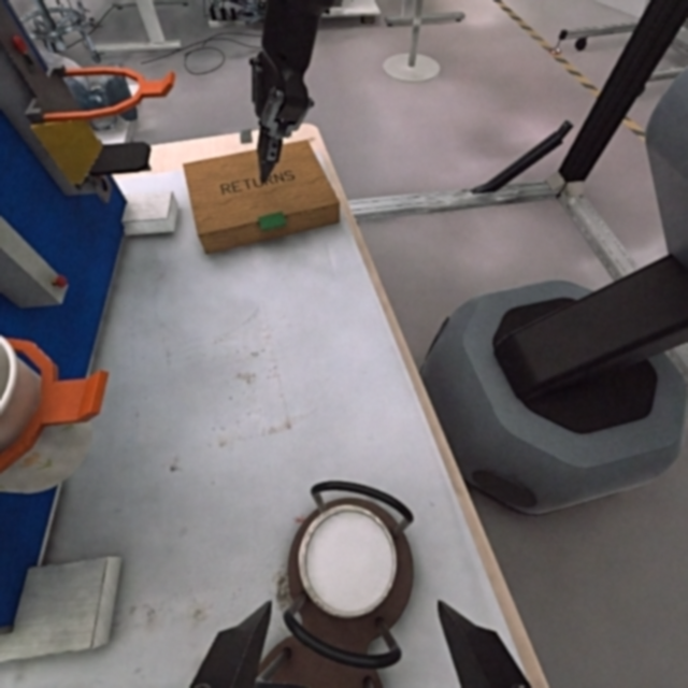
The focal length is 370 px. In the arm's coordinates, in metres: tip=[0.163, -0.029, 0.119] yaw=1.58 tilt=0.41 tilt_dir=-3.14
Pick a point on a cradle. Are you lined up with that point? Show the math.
Cradle: at (80, 159)
Going straight down, the gripper lands at: (352, 595)
Error right in the picture ≈ -0.242 m
Error up in the picture ≈ 0.329 m
Picture right, in the arm's axes = (cos(yaw), sin(yaw)) = (cos(1.58), sin(1.58)) = (-0.009, 1.000)
Picture up, in the arm's axes = (-sin(yaw), cos(yaw)) = (-1.000, -0.009)
Move = error right × picture right + error up × picture up = -0.242 × (-0.009, 1.000) + 0.329 × (-1.000, -0.009) = (-0.327, -0.245) m
Target = tip + move = (0.163, -0.029) + (-0.327, -0.245) = (-0.164, -0.274) m
Distance to move = √((-0.327)² + (-0.245)²) = 0.409 m
Lined up (within 0.02 m)? 0.409 ≥ 0.02, so no
